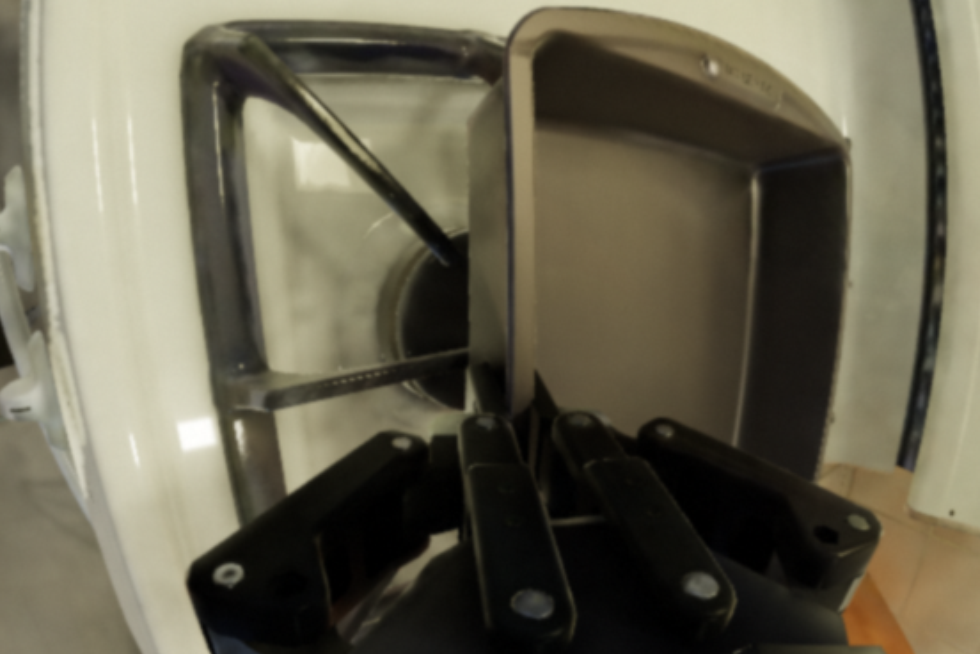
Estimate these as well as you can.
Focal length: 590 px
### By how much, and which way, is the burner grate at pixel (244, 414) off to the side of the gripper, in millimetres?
Left: 83 mm

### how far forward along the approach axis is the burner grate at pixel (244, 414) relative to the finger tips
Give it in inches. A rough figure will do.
1 in

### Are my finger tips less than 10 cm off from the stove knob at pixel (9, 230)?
Nope

